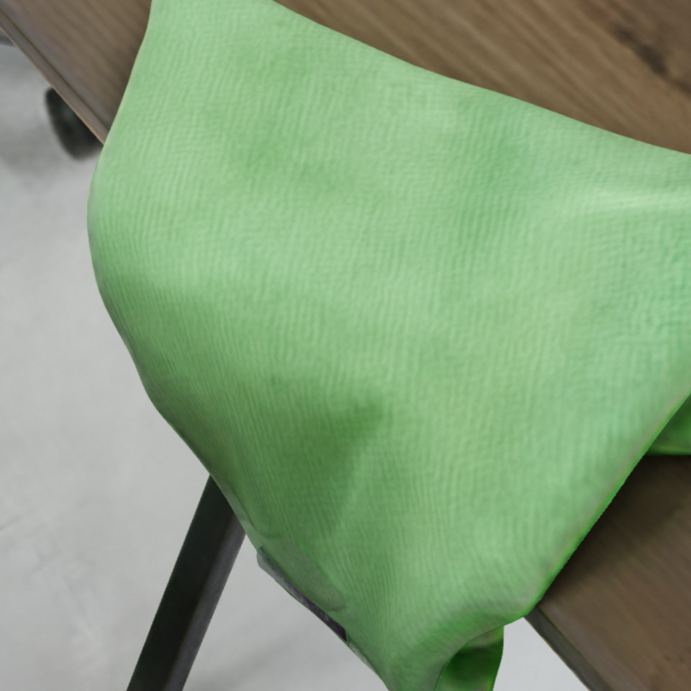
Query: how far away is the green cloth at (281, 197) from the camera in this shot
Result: Approximately 41.7 centimetres
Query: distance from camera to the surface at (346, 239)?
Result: Approximately 40.7 centimetres
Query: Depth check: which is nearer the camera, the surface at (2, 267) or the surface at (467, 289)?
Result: The surface at (467, 289)
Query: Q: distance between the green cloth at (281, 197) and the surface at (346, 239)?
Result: Approximately 2.0 centimetres
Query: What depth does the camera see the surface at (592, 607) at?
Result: Approximately 36.7 centimetres
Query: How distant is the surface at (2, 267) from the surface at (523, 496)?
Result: Approximately 106.2 centimetres
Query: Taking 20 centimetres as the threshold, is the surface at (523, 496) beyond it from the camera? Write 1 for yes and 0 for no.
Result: 1
